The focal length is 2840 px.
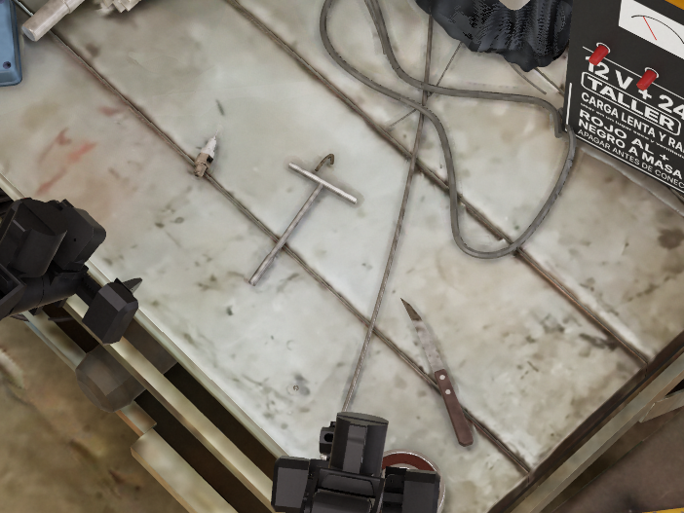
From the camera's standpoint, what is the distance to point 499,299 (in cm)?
343.5

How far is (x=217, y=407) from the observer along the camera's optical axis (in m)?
3.953

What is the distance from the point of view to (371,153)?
3530 mm

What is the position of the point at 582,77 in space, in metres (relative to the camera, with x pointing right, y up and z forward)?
(0.286, 0.214, 3.393)

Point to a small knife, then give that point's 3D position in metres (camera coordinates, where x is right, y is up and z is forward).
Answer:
[462,424], at (0.142, -0.199, 3.350)

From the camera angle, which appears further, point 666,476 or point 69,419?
point 69,419

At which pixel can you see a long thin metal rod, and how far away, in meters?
(396, 233), 3.472 meters

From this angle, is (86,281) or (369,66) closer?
(86,281)

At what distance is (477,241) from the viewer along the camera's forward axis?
3.471 meters

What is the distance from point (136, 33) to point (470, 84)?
430 millimetres

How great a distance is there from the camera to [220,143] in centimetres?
354.1

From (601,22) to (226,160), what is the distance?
537 millimetres

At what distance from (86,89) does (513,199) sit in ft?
1.832

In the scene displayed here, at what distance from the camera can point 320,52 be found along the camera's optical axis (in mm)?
3598

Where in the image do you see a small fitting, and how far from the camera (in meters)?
[204,159], 3.510 meters

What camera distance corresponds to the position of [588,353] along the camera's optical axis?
340.0 cm

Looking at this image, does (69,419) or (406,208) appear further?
(69,419)

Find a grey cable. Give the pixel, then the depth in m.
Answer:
(485, 254), 3.452 m

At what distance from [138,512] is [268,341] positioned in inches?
35.26

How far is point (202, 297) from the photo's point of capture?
3446mm

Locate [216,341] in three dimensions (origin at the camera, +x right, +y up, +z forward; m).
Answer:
(-0.151, -0.102, 3.419)
